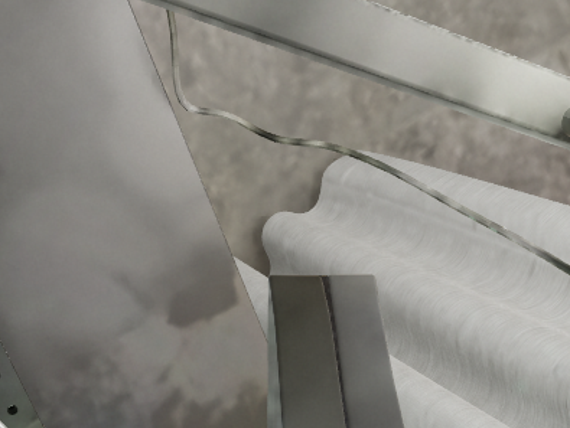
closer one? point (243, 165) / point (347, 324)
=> point (347, 324)
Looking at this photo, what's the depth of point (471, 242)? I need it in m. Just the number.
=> 1.34
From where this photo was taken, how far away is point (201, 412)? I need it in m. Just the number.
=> 0.79
